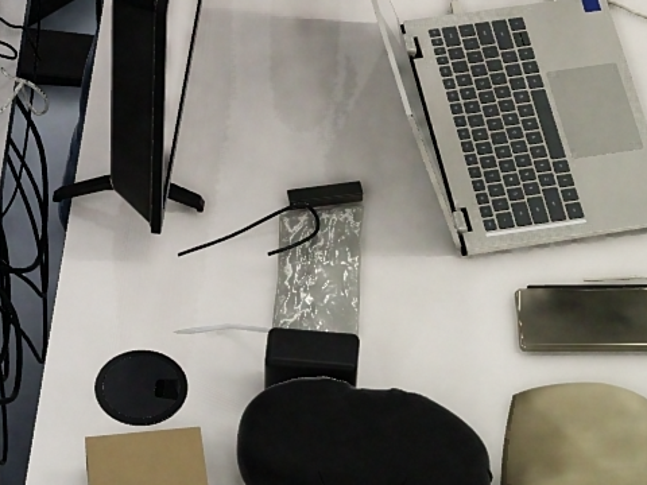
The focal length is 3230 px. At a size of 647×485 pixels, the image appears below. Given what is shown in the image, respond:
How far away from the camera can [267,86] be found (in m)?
3.413

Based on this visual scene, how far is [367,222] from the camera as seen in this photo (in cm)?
330.1

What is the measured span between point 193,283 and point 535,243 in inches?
13.79

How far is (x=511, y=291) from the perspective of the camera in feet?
10.668

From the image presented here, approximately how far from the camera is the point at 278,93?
3.407 meters

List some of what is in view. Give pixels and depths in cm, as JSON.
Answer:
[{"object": "flat rectangular case", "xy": [615, 313], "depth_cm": 322.4}, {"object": "black monitor", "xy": [142, 34], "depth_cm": 303.6}, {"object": "open silver laptop", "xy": [516, 143], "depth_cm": 335.3}]

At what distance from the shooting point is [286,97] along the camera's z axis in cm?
340.4

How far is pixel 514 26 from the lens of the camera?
3.455 meters

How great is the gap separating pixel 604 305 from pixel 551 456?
201 mm

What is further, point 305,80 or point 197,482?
point 305,80

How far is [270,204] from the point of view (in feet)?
10.870

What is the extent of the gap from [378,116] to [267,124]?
4.60 inches

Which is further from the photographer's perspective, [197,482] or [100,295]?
[100,295]

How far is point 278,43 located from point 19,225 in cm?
92.5

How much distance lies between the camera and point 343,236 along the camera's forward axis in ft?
10.755

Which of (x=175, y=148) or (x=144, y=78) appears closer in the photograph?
(x=144, y=78)

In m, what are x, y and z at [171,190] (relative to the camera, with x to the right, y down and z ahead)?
(-0.154, -0.053, 3.279)

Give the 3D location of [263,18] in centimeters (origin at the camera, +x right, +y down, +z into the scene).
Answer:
(-6.4, -24.1, 347.4)
